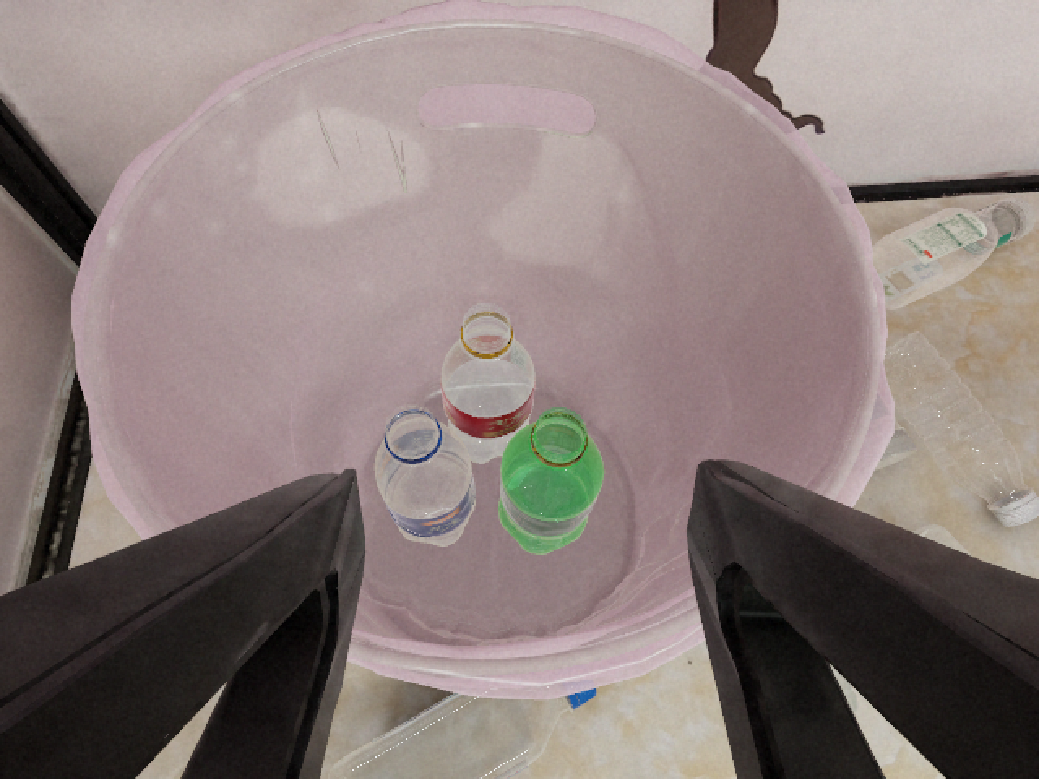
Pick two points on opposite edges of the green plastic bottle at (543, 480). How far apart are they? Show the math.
True span ≈ 5.8 cm
Endpoints: (500, 478), (602, 483)
Apparent span = √((602 − 500)² + (483 − 478)²) = 102 px
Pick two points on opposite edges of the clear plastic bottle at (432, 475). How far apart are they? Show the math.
True span ≈ 5.6 cm
Endpoints: (375, 475), (472, 475)
Apparent span = 472 − 375 = 97 px
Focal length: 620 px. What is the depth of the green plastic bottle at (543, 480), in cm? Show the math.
Depth = focal length × true span ÷ apparent span = 620 × 5.8 ÷ 102 = 35.3 cm
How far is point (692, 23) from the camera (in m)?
0.50
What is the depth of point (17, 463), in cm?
49.8
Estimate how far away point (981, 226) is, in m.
0.54
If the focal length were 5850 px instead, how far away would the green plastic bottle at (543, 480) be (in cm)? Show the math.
Depth = focal length × true span ÷ apparent span = 5850 × 5.8 ÷ 102 = 332.6 cm
